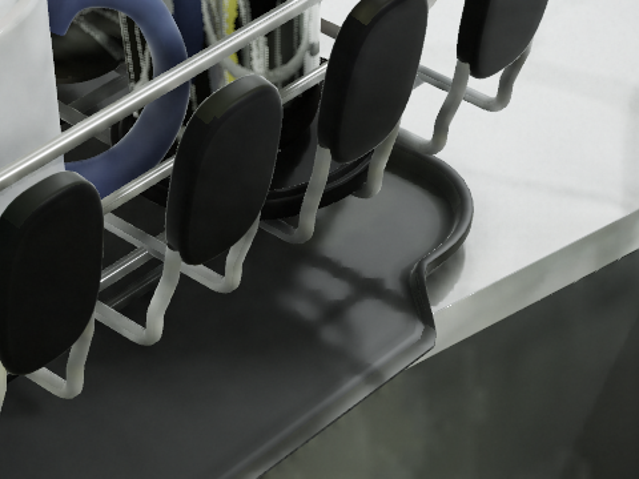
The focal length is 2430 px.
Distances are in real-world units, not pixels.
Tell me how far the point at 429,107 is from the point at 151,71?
178 millimetres

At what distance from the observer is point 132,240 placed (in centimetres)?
71.1

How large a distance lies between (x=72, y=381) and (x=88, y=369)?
97 mm

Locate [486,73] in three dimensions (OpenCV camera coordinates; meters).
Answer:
(0.050, -0.049, 0.723)

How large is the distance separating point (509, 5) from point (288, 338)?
0.13m

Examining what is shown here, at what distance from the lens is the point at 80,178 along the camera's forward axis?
0.59 m

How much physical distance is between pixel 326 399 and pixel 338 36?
5.03 inches

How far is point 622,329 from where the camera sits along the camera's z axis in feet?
2.76

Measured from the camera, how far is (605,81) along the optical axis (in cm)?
87.5

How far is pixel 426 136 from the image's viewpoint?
851 mm

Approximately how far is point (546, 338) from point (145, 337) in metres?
0.19

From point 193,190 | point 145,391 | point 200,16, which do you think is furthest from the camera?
point 145,391

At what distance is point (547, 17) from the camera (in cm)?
91.1

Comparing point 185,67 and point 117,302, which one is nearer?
point 185,67

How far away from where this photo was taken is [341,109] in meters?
0.67

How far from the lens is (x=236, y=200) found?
2.128ft

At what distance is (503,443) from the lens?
828mm

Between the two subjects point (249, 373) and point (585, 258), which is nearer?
point (249, 373)

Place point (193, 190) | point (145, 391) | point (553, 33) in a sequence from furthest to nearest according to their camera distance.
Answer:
point (553, 33) > point (145, 391) > point (193, 190)

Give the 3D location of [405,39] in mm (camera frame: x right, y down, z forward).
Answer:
(24, -55, 671)

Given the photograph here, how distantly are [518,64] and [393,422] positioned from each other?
12.6cm

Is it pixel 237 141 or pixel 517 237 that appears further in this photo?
pixel 517 237

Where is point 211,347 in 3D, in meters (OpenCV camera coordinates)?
(-0.034, 0.034, 0.752)
